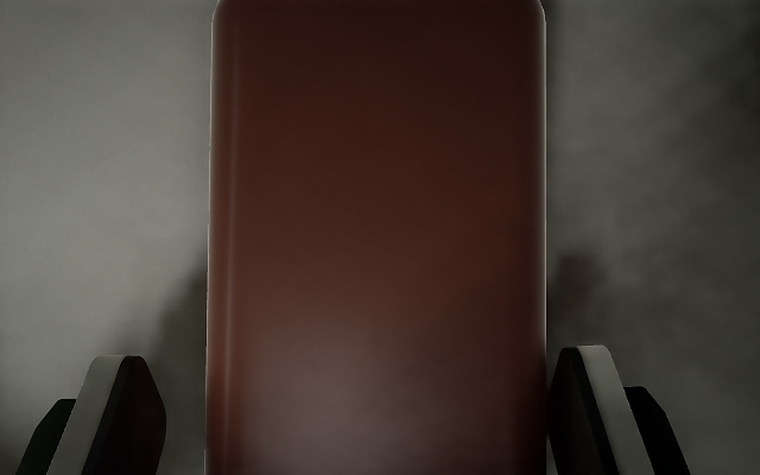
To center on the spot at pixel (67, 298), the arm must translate left.
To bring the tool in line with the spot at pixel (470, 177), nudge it right.
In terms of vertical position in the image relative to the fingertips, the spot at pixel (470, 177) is further up.
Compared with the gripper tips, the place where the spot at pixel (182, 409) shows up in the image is lower.
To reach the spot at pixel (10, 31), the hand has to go left.
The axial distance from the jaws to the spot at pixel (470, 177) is 0.2 inches.
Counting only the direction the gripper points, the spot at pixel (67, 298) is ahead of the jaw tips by 0.8 inches.
